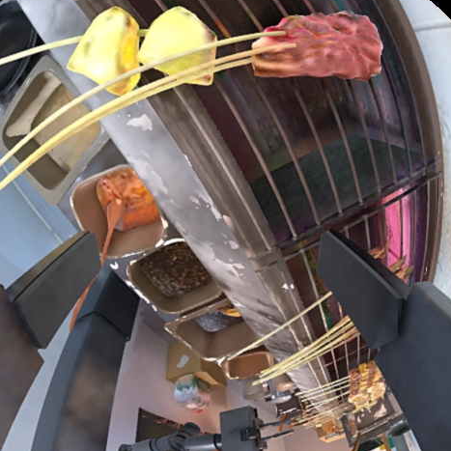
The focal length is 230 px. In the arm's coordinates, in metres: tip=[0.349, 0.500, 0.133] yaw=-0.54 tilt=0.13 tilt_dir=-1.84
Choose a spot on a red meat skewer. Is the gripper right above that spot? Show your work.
Red meat skewer: at (317, 36)
Where the gripper would land: (204, 179)
Gap right in the image: about 0.056 m
Gap up in the image: about 0.097 m
Image right, in the arm's axes = (cos(yaw), sin(yaw)) = (cos(-0.54), sin(-0.54)) = (0.858, -0.514)
Image up, in the arm's axes = (-sin(yaw), cos(yaw)) = (0.514, 0.858)
Move = gap right * image right + gap up * image up = 0.056 * (0.858, -0.514) + 0.097 * (0.514, 0.858) = (0.098, 0.054) m
Target = tip + move = (0.349, 0.500) + (0.098, 0.054) = (0.447, 0.554) m
Distance to move = sqrt(0.098^2 + 0.054^2) = 0.112 m
Lined up (within 0.02 m)? 0.112 >= 0.02, so no
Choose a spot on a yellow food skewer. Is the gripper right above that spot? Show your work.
Yellow food skewer: at (98, 59)
Where the gripper would land: (204, 179)
Gap right in the image: about -0.056 m
Gap up in the image: about 0.081 m
Image right, in the arm's axes = (cos(yaw), sin(yaw)) = (cos(-0.54), sin(-0.54)) = (0.858, -0.514)
Image up, in the arm's axes = (-sin(yaw), cos(yaw)) = (0.514, 0.858)
Move = gap right * image right + gap up * image up = -0.056 * (0.858, -0.514) + 0.081 * (0.514, 0.858) = (-0.006, 0.098) m
Target = tip + move = (0.349, 0.500) + (-0.006, 0.098) = (0.343, 0.598) m
Distance to move = sqrt((-0.006)^2 + 0.098^2) = 0.098 m
Lined up (within 0.02 m)? 0.098 >= 0.02, so no
